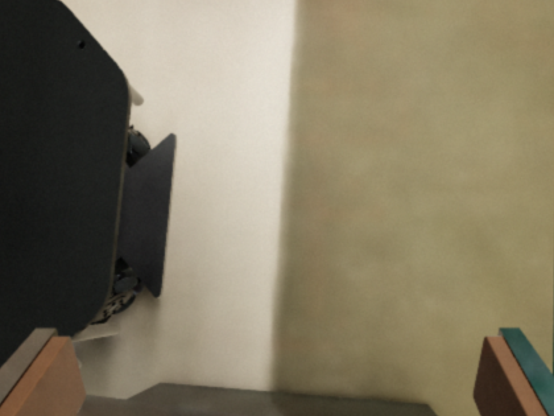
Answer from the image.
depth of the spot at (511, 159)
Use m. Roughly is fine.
0.90 meters

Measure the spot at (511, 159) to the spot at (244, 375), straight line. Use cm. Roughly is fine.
63 centimeters

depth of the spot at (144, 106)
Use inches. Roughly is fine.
40 inches

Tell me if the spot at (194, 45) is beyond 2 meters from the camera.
no

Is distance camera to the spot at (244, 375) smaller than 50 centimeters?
no

